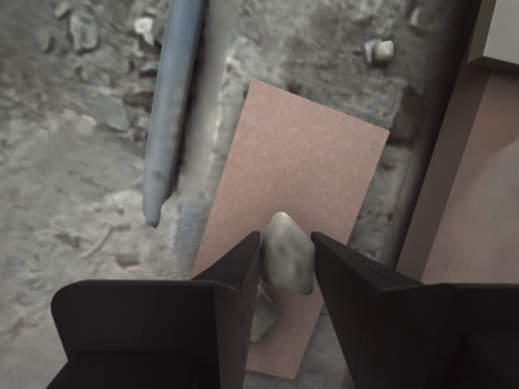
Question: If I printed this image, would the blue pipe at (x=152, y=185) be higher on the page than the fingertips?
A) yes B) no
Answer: A

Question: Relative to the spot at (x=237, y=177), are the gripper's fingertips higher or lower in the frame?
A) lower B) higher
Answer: A

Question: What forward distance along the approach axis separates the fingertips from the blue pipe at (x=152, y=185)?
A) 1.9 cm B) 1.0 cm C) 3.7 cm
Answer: C

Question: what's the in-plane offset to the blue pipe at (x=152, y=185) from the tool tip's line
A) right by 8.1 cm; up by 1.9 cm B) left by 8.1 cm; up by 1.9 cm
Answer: B

